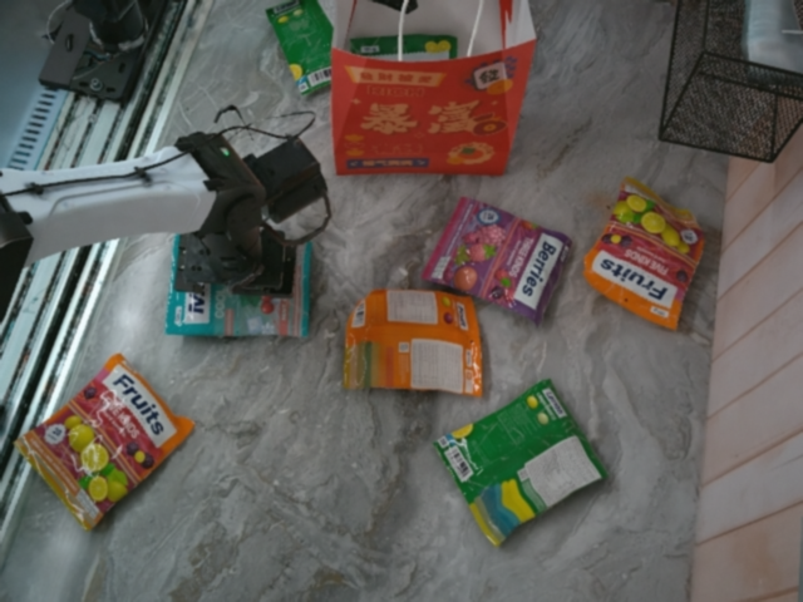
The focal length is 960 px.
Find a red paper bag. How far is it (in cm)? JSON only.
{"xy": [454, 119], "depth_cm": 105.4}
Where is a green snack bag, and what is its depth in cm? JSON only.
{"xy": [505, 488], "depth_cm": 100.7}
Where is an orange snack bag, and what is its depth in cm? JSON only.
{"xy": [382, 346], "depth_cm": 105.9}
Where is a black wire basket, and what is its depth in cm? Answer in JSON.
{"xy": [703, 31], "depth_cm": 81.2}
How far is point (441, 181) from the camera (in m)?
1.18
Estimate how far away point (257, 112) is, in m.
1.21
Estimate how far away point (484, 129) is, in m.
1.08
